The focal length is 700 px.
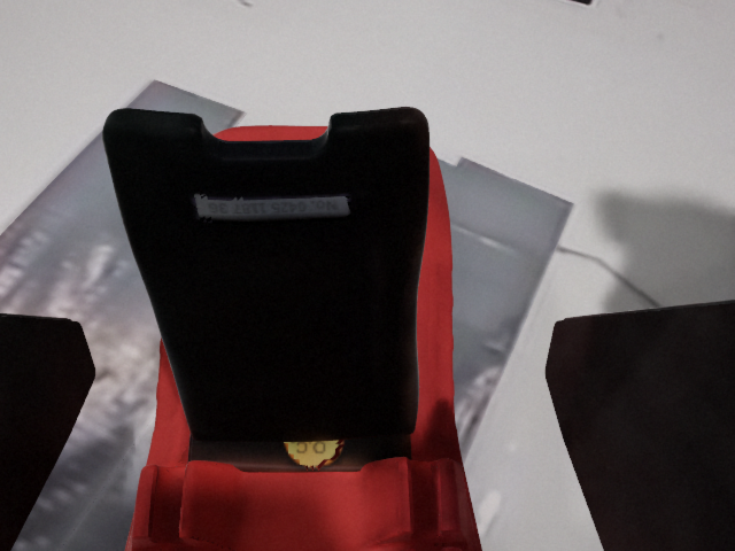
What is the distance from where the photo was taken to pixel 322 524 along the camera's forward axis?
0.146 meters

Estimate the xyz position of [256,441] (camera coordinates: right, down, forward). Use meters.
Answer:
(-0.024, 0.037, 0.154)

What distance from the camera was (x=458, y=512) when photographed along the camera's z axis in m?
0.140

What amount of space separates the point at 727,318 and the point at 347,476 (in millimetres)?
107

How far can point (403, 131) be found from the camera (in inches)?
3.83

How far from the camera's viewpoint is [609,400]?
86 millimetres

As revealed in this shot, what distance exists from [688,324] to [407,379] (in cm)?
7.8

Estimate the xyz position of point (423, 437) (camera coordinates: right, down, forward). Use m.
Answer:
(0.013, 0.037, 0.160)

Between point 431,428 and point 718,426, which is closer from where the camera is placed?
point 718,426

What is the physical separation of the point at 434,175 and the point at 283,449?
0.092 m

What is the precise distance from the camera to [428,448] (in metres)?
0.159

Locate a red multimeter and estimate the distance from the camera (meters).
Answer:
(267, 286), 0.119 meters

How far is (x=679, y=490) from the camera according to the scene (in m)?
0.069

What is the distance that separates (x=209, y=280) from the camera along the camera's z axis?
11.8cm

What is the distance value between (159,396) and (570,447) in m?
0.105

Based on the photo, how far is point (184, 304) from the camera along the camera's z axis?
0.122 meters

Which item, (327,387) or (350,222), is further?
(327,387)

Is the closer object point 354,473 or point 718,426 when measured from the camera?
point 718,426
